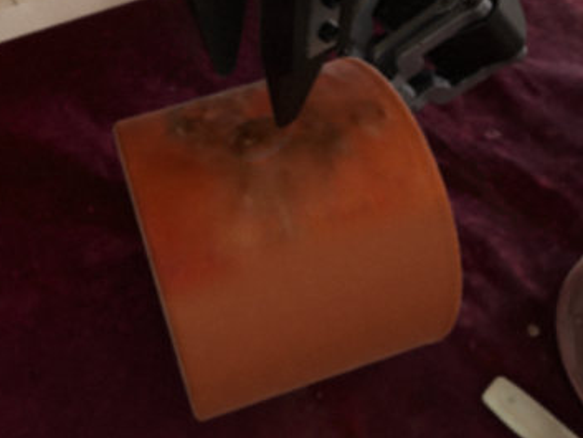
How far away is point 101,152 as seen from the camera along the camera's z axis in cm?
35.2

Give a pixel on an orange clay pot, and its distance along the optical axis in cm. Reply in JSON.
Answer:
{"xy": [327, 273], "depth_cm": 21.2}

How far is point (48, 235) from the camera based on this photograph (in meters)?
0.324

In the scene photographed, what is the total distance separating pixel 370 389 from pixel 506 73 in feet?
0.679

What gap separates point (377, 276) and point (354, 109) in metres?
0.055

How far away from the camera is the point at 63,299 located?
1.009ft

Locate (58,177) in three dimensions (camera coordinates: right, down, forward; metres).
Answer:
(-0.122, -0.022, 0.342)

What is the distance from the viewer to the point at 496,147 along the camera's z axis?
1.212 ft

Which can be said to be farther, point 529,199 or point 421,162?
point 529,199

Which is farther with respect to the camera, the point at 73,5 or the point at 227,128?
the point at 73,5

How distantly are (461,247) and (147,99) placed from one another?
0.187 meters

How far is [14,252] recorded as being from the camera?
31.8 cm

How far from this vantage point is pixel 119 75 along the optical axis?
38.2cm

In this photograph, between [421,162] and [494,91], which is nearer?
[421,162]

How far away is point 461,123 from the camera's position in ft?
1.241

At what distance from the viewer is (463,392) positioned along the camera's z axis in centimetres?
30.0

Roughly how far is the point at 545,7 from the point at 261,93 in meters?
0.281

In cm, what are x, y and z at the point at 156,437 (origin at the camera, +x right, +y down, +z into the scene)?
(-5.6, 8.9, 28.0)
